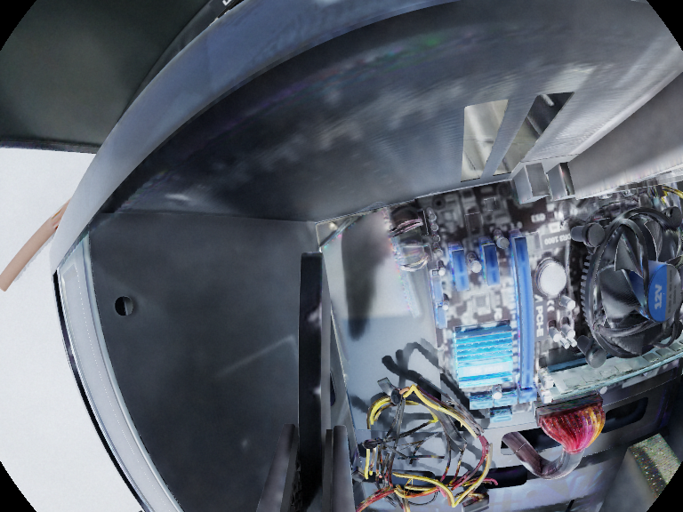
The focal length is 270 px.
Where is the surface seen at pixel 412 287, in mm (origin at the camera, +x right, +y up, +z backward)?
(50, -22, -187)

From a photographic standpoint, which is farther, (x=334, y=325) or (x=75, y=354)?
(x=334, y=325)

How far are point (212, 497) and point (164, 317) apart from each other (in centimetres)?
8.8

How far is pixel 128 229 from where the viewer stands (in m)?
0.08

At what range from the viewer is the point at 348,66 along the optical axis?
0.04 m

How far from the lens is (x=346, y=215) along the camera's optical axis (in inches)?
8.33

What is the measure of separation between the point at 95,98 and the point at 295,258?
0.30m

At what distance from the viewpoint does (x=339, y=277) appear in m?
0.21

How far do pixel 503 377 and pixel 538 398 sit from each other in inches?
1.63

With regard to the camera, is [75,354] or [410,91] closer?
[410,91]

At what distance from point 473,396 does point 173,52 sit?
42.6cm

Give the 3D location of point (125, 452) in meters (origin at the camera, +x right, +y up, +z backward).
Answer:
(-0.111, -0.101, -0.083)

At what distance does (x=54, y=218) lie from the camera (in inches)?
10.17

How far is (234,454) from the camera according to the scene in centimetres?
10.2

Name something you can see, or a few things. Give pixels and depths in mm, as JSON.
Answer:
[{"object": "main power plug", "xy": [574, 429], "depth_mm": 102}, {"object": "brown wooden strip", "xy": [38, 241], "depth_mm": 236}]

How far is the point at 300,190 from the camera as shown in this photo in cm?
11.4

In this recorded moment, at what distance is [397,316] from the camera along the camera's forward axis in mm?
193

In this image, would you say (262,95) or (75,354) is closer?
(262,95)
